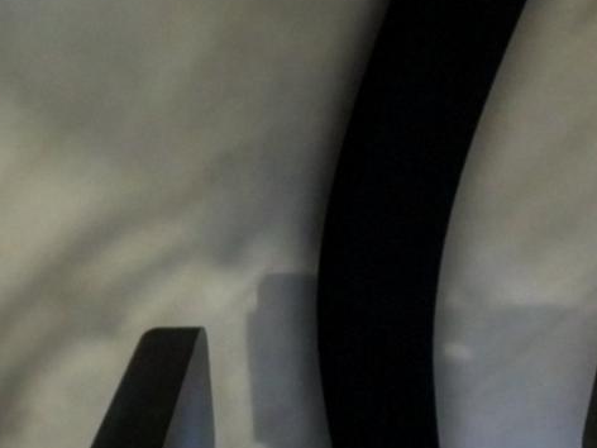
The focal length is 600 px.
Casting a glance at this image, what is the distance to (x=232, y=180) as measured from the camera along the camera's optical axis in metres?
0.089

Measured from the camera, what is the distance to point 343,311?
88 mm

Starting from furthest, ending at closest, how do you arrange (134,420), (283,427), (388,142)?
1. (283,427)
2. (388,142)
3. (134,420)

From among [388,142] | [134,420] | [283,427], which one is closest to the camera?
[134,420]

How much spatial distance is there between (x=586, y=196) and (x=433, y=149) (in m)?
0.027

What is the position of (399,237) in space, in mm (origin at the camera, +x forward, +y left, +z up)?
(84, -14, -2)

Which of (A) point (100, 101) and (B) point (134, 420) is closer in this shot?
(B) point (134, 420)

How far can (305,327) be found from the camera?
0.318 feet

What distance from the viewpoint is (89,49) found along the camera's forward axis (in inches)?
3.25

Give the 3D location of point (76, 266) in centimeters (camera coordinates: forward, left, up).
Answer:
(9.4, 3.5, -0.7)

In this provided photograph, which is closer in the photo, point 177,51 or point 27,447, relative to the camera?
point 177,51

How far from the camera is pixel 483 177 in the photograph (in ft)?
0.287

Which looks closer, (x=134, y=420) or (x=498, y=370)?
(x=134, y=420)

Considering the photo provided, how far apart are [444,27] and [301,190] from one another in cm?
3.0

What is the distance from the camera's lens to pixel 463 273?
0.093 meters

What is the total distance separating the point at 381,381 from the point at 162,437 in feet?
0.157

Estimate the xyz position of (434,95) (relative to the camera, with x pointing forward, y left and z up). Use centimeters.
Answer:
(7.7, -1.7, 1.6)

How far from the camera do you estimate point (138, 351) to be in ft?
0.215

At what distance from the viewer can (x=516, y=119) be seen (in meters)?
0.085

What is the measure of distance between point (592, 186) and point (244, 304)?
0.055m

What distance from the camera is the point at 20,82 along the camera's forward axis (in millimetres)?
84

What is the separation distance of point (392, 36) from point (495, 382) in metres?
0.060
